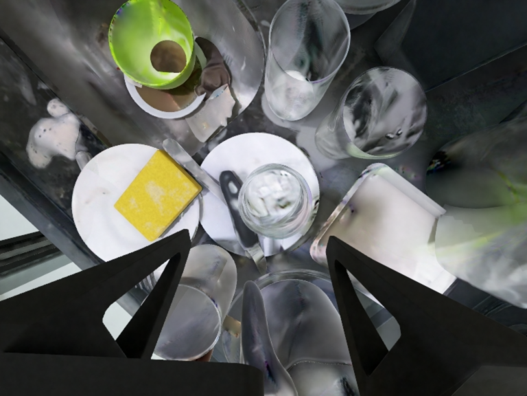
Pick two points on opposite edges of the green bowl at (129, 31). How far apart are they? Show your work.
Real span ≈ 16.1 cm
Edges: (109, 44), (195, 44)
Apparent span = 195 − 109 = 86 px
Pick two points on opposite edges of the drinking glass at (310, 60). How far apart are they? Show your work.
Real span ≈ 6.5 cm
Edges: (267, 56), (342, 63)
Apparent span = √((342 − 267)² + (63 − 56)²) = 75 px
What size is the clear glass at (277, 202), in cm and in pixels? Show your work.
Real span ≈ 6.6 cm
Edges: (242, 185), (309, 218)
Apparent span = √((309 − 242)² + (218 − 185)²) = 75 px
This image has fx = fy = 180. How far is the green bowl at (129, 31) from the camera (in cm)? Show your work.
Distance = focal length × real span / apparent span = 180 × 16.1 / 86 = 33.7 cm
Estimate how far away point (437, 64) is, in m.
0.20
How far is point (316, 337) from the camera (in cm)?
18.0
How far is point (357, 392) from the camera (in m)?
0.15
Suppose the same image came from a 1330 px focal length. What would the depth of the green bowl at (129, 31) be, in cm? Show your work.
Distance = focal length × real span / apparent span = 1330 × 16.1 / 86 = 249.0 cm
